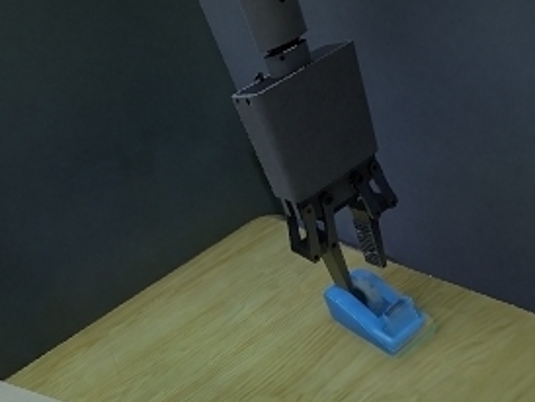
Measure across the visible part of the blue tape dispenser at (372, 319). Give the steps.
True size ≈ 6.1 cm
Edges: (360, 337), (394, 288)
Apparent size = √((394 - 360)² + (337 - 288)²) = 60 px
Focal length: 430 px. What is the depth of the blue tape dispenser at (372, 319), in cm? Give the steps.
Distance from the camera = focal length · true size / apparent size = 430 · 6.1 / 60 = 43.7 cm
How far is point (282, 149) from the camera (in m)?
0.33
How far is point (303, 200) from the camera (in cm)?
34.9
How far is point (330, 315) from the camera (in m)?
0.49
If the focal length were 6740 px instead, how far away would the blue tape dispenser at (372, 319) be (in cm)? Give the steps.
Distance from the camera = focal length · true size / apparent size = 6740 · 6.1 / 60 = 685.2 cm
